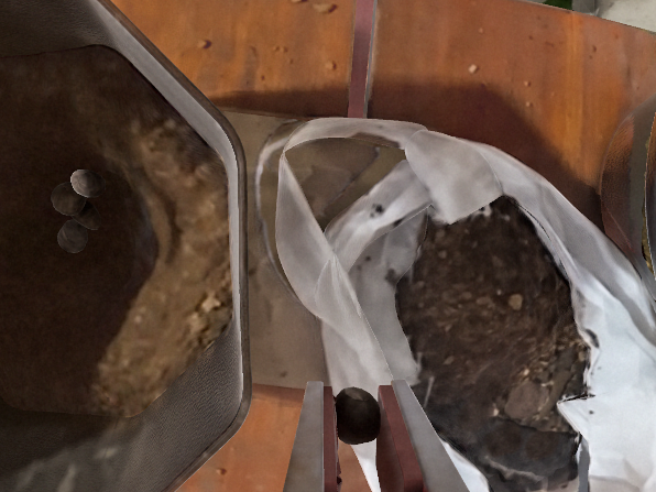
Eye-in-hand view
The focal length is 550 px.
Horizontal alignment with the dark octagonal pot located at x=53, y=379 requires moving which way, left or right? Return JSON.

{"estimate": "left"}

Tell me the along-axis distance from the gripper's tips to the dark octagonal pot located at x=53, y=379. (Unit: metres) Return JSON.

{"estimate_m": 0.090}

